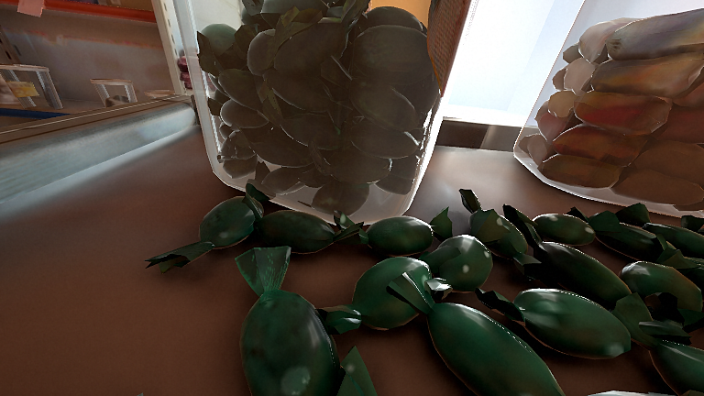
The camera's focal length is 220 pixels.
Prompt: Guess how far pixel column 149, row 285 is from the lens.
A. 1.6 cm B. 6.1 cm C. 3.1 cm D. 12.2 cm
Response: B

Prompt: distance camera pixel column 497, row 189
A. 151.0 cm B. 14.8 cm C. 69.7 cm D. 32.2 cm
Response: B

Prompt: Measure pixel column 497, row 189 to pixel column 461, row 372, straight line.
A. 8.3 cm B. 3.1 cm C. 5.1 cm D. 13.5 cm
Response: D

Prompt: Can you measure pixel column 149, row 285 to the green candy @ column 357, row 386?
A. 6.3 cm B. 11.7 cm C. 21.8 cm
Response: A

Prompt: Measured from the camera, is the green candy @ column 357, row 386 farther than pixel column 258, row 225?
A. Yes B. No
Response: B

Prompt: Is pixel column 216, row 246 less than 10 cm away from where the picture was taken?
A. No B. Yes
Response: B

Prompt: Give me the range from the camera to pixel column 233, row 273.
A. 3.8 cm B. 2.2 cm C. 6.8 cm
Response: C

